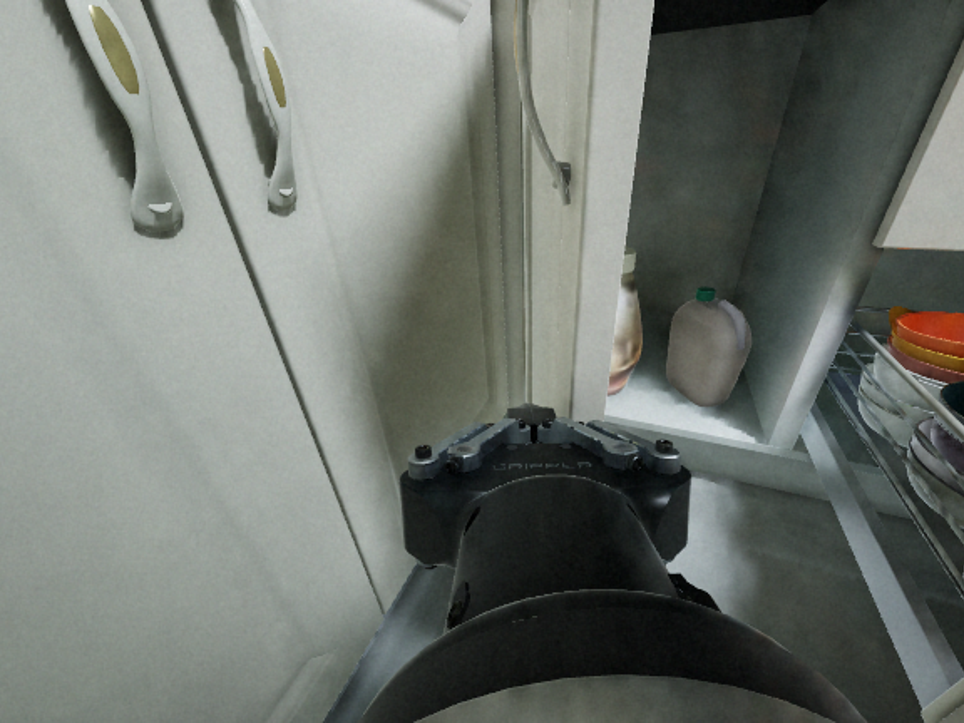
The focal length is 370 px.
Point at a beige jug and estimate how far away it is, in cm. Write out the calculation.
Pixel: (705, 357)
Opposite edges: (684, 394), (726, 301)
Size in the image = sqrt((726 - 684)**2 + (394 - 301)**2) = 102 px
Real size ~ 17.6 cm
Depth = focal length * real size / size in the image = 370 * 17.6 / 102 = 63.8 cm
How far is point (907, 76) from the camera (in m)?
0.36
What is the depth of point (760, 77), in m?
0.73
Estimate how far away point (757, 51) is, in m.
0.72
